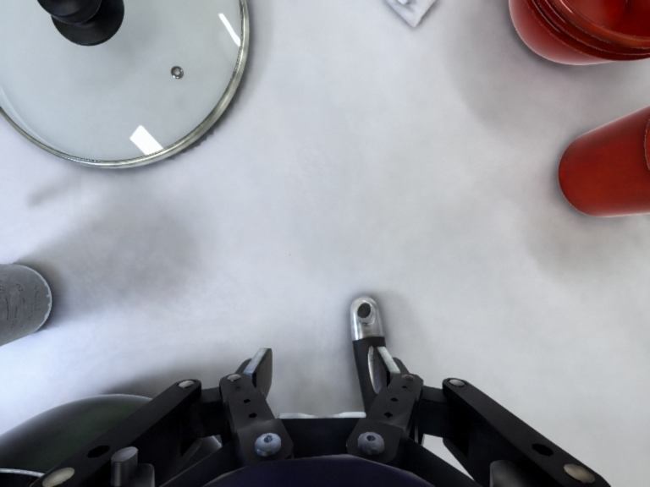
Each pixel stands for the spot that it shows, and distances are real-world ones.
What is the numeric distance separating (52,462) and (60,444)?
0.050ft

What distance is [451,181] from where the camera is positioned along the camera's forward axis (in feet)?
0.85

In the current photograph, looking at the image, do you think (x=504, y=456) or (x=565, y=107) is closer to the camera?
(x=504, y=456)

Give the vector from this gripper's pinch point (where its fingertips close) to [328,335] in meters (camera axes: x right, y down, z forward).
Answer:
(0.005, 0.016, 0.091)

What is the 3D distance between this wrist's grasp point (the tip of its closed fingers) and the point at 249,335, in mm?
116

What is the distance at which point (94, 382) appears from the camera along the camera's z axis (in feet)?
0.86

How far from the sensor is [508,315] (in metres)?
0.26

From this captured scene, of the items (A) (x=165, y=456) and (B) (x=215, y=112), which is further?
(B) (x=215, y=112)

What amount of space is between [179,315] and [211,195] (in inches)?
4.57

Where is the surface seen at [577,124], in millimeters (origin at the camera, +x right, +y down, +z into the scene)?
(232, -109, 258)

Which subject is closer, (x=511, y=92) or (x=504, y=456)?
(x=504, y=456)

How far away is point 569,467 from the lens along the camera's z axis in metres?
0.07

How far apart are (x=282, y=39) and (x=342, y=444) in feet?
1.01

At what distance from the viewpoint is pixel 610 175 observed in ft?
0.68

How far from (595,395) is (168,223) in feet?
1.40

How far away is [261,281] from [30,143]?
25.2cm

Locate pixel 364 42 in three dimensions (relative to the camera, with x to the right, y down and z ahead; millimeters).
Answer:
(36, -186, 260)

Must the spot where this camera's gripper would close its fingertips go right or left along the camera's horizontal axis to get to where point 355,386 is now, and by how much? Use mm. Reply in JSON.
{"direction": "right", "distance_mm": 30}

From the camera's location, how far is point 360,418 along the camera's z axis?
80mm

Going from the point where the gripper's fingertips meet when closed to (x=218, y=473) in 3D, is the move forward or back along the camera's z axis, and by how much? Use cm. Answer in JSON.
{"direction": "back", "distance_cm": 10.0}

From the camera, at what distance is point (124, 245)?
262 millimetres

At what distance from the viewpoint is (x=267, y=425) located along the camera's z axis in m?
0.08

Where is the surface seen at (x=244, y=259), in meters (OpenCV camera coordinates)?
(-0.075, 0.015, 0.261)

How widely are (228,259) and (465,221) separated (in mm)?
223

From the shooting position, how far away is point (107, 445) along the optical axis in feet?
0.26
